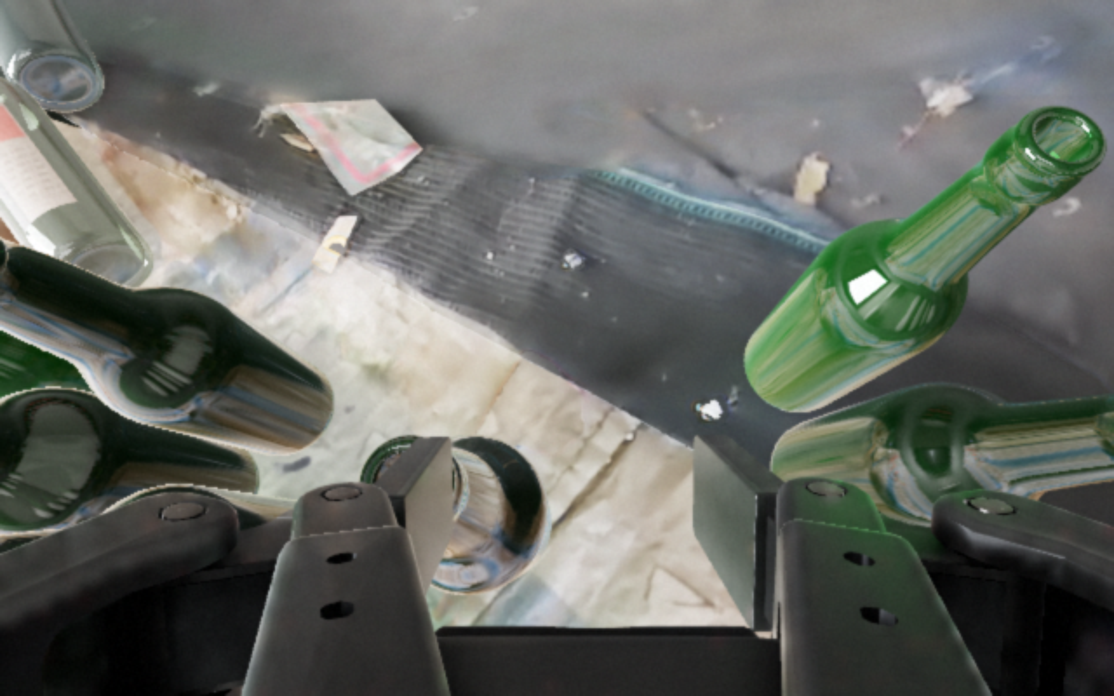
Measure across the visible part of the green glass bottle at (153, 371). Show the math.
True size ≈ 6.7 cm
Endpoints: (140, 422), (177, 287)
Size in pixels = √((177 - 140)² + (422 - 287)²) = 140 px
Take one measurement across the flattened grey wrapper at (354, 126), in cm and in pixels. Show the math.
True size ≈ 6.6 cm
Endpoints: (320, 153), (382, 106)
Size in pixels = √((382 - 320)² + (153 - 106)²) = 78 px
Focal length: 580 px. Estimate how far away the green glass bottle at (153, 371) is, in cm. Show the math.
Depth = focal length × true size / size in pixels = 580 × 6.7 / 140 = 27.8 cm
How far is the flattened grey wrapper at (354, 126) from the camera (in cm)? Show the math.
Depth = focal length × true size / size in pixels = 580 × 6.6 / 78 = 49.1 cm
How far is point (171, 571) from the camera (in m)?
0.06
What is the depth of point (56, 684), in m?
0.06
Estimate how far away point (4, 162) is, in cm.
40.9
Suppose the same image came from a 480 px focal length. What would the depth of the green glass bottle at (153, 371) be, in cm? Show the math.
Depth = focal length × true size / size in pixels = 480 × 6.7 / 140 = 23.0 cm
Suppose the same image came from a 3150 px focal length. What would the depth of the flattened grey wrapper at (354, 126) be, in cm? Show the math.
Depth = focal length × true size / size in pixels = 3150 × 6.6 / 78 = 266.5 cm
